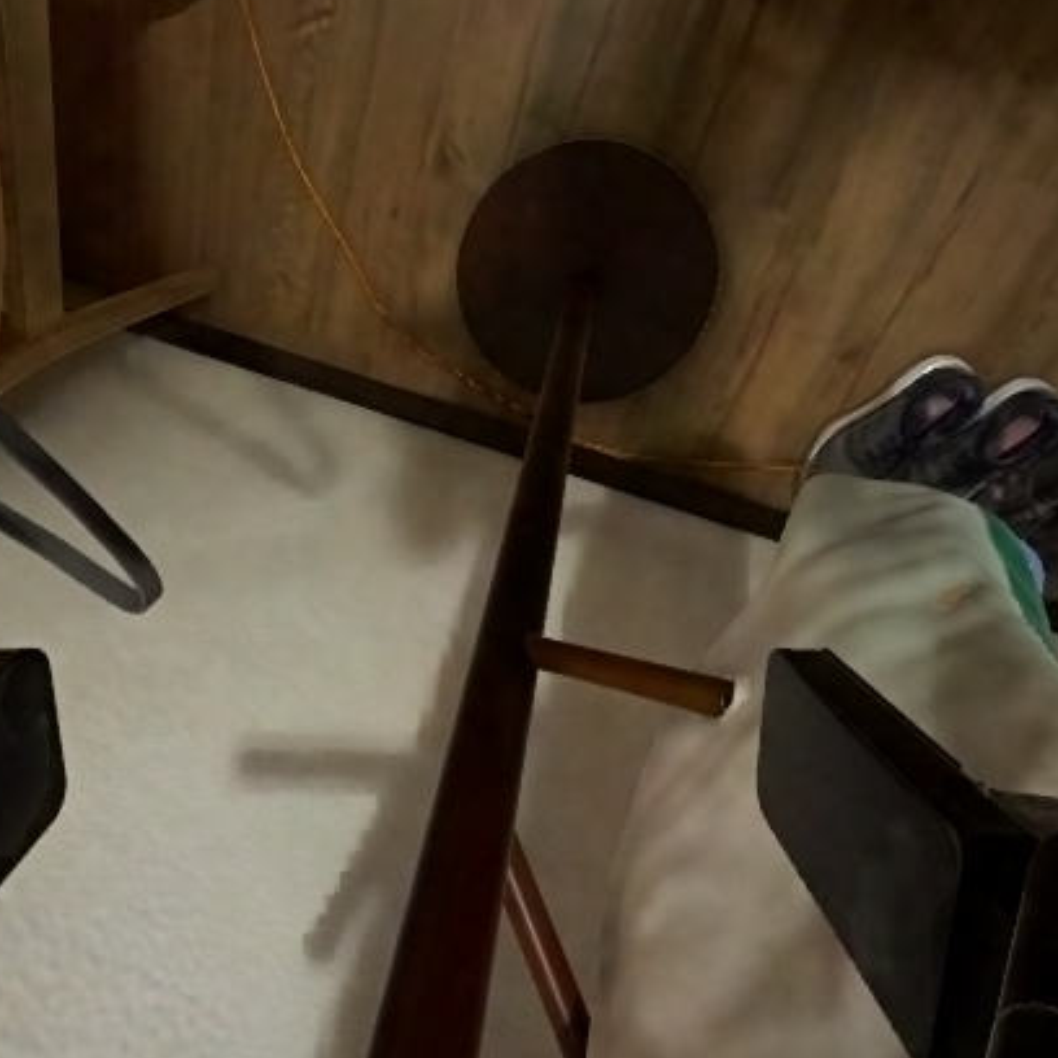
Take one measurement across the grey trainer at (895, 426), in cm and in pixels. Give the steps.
Physical span ≈ 10.9 cm
Edges: (876, 399), (919, 458)
Span in pixels = √((919 − 876)² + (458 − 399)²) = 73 px
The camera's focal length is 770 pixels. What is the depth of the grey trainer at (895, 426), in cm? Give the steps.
Depth = focal length × physical span ÷ span in pixels = 770 × 10.9 ÷ 73 = 115.0 cm
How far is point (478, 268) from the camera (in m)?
1.187
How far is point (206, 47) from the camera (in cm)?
112.2
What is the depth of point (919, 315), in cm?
112.0
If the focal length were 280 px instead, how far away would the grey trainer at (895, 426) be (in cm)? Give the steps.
Depth = focal length × physical span ÷ span in pixels = 280 × 10.9 ÷ 73 = 41.8 cm
